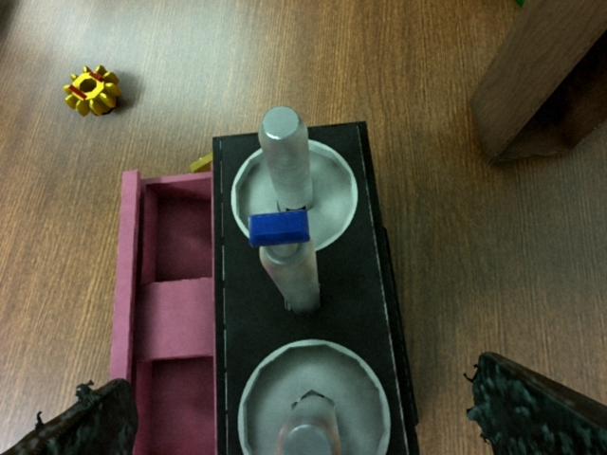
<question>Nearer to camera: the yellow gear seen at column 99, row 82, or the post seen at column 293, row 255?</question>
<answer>post</answer>
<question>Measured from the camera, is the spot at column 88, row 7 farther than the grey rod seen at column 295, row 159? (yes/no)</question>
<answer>Yes.</answer>
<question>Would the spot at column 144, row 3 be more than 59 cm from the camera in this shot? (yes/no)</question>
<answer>No.</answer>
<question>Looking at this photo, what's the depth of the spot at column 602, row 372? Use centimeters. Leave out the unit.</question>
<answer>22.1</answer>
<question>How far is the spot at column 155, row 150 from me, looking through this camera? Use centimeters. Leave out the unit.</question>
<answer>28.2</answer>
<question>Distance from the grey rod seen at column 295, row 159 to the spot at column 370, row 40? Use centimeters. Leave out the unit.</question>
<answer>25.0</answer>
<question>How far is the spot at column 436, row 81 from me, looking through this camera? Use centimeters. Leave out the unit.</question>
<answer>28.8</answer>
